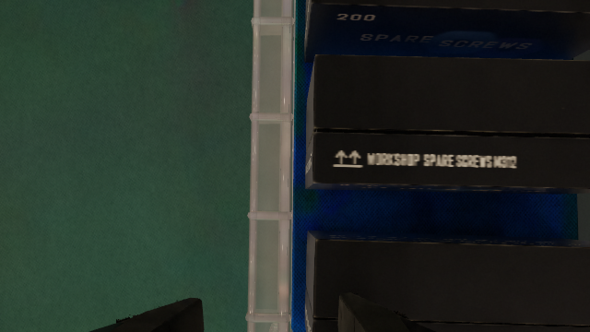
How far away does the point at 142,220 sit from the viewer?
1.039ft

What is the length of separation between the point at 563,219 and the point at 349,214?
11.9cm

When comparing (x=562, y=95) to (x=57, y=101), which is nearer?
(x=562, y=95)

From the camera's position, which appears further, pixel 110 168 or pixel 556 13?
pixel 110 168

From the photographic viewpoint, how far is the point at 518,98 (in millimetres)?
210

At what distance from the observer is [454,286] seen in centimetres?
20.3

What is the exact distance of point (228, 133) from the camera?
1.055 ft

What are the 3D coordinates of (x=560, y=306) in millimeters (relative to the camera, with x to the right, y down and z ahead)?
(103, 55, 203)

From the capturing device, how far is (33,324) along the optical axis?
311mm

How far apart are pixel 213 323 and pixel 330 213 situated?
98mm

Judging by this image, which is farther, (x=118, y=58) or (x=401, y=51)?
(x=118, y=58)

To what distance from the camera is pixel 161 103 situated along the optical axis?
12.73 inches

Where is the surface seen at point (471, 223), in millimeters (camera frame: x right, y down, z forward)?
(99, 32, 293)

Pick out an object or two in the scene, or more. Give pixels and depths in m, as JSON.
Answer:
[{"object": "black box", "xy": [387, 88], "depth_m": 0.209}]

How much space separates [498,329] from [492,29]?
130 mm

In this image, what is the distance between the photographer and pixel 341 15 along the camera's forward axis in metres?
0.224

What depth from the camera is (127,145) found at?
1.053 feet

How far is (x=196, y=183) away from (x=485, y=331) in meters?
0.186
